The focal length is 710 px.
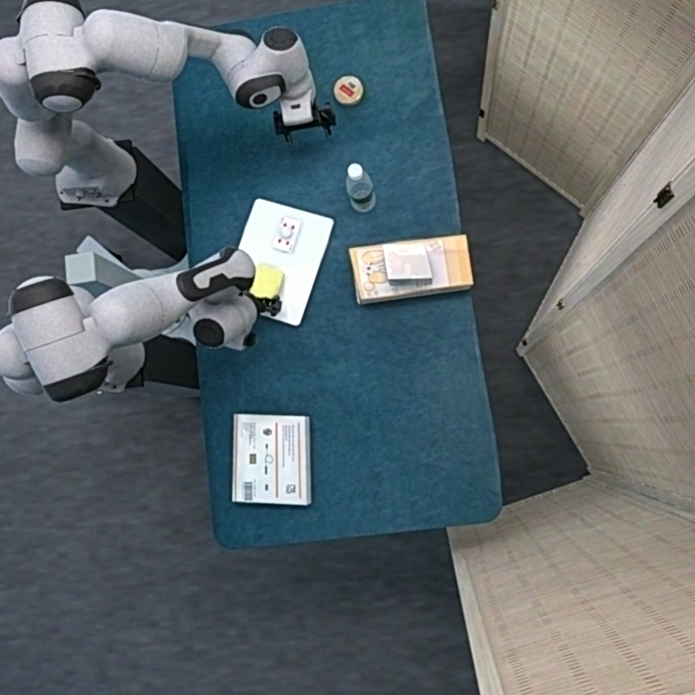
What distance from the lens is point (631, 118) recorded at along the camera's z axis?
175.5 cm

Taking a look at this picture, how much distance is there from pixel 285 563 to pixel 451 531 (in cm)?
61.5

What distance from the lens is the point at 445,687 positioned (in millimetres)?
2339

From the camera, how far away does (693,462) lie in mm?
1286

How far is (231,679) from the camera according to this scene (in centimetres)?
241.7

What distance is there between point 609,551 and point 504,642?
41.0 centimetres

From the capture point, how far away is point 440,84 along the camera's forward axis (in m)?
2.572

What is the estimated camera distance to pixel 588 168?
2.138 meters

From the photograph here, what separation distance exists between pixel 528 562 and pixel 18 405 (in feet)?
6.499

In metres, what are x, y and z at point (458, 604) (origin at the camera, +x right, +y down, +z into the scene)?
(0.368, 0.852, 2.364)

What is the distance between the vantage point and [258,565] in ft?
8.038

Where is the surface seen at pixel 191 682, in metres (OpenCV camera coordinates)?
(-0.537, 1.150, 2.430)

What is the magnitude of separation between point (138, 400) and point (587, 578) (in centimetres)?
179.5

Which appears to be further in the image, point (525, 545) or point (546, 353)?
point (546, 353)

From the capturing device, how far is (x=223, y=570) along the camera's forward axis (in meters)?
2.461

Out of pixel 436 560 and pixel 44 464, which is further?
pixel 44 464

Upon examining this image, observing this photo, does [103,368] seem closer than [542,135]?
Yes
